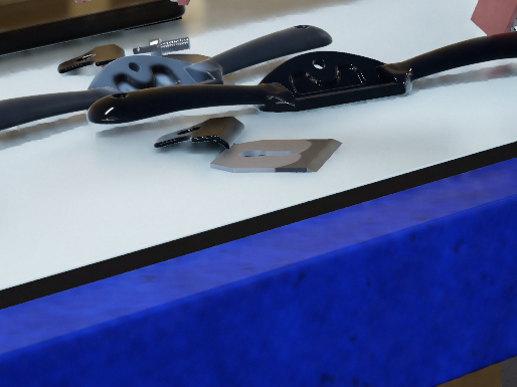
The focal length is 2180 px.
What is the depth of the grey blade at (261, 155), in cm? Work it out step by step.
True span ~ 4.2 cm
Edge pixels: (216, 157), (331, 154)
Apparent span = sqrt((331 - 216)**2 + (157 - 154)**2) = 115 px
Depth = focal length * true span / apparent span = 2180 * 4.2 / 115 = 79.6 cm
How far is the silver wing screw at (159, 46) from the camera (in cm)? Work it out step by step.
True span ~ 2.2 cm
Edge pixels: (142, 46), (190, 46)
Apparent span = 190 - 142 = 48 px
Depth = focal length * true span / apparent span = 2180 * 2.2 / 48 = 99.9 cm
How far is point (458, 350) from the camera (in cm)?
72.7
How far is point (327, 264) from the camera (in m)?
0.685
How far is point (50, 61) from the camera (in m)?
1.023
